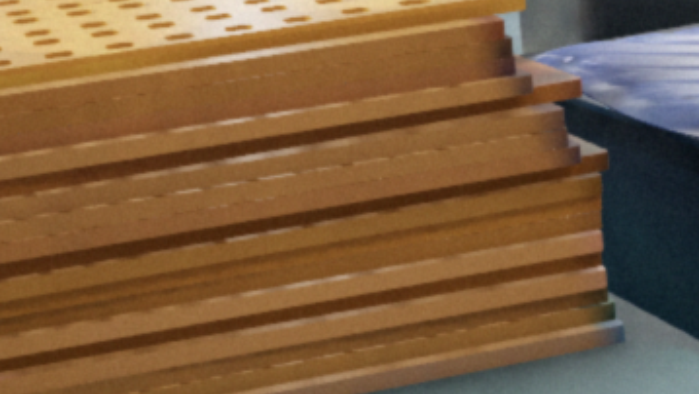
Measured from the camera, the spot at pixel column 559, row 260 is 99.2 cm away.
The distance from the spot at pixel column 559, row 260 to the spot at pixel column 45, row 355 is 22.5 cm.
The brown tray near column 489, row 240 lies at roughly 98.3 cm from the camera.
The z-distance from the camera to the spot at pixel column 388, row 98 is 95.3 cm.
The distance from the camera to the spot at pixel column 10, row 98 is 91.9 cm.
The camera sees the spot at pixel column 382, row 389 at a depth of 96.7 cm.
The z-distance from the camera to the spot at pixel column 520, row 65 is 103.6 cm.
